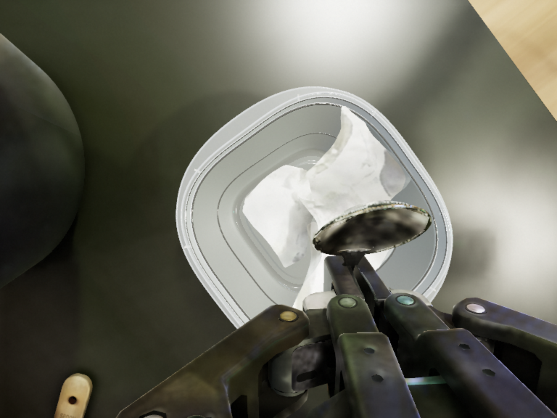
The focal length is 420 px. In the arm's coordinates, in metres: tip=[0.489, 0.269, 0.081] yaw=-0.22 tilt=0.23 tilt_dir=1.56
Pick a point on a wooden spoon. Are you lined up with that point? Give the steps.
Wooden spoon: pixel (79, 384)
Going straight down, the gripper lands at: (306, 232)
Error right in the picture ≈ -0.188 m
Error up in the picture ≈ -0.121 m
Picture right, in the arm's axes = (cos(yaw), sin(yaw)) = (cos(-0.22), sin(-0.22)) = (0.976, -0.218)
Picture up, in the arm's axes = (-sin(yaw), cos(yaw)) = (0.218, 0.976)
Move = error right · picture right + error up · picture up = -0.188 · (0.976, -0.218) + (-0.121) · (0.218, 0.976) = (-0.210, -0.077) m
Goal = tip + move = (0.489, 0.269) + (-0.210, -0.077) = (0.279, 0.192) m
Length of the move = √((-0.210)² + (-0.077)²) = 0.224 m
Lined up (within 0.02 m)? 0.224 ≥ 0.02, so no
